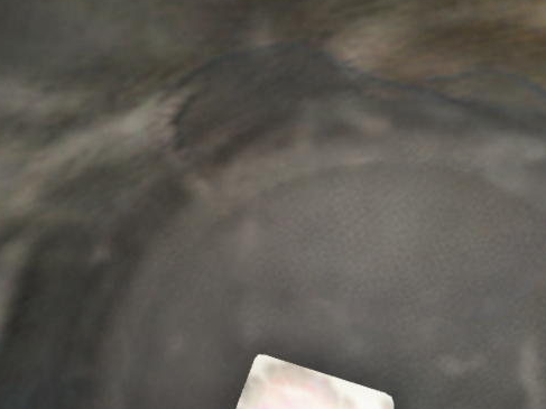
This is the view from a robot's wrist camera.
Q1. The spot at (392, 390) and the spot at (381, 251): distance, in cm?
A1. About 3.3 centimeters.

Q2. hey which is further back, the spot at (470, 331) or the spot at (114, 101)
A2. The spot at (470, 331).

Q3. Which of the spot at (150, 160) and the spot at (392, 390) is the camera farther from?
A3. The spot at (392, 390).

Q4. Estimate the distance between the camera and the spot at (381, 251). [cm]
A4. About 11.9 centimeters.

Q5. What is the direct line distance between the spot at (470, 331) and the spot at (150, 160), in cm?
A5. About 7.8 centimeters.

Q6. Is the spot at (216, 233) less than 8 centimeters out from the lens? Answer yes or no.
A6. No.

Q7. depth from camera for the spot at (414, 109)
[cm]
A7. About 10.9 centimeters.

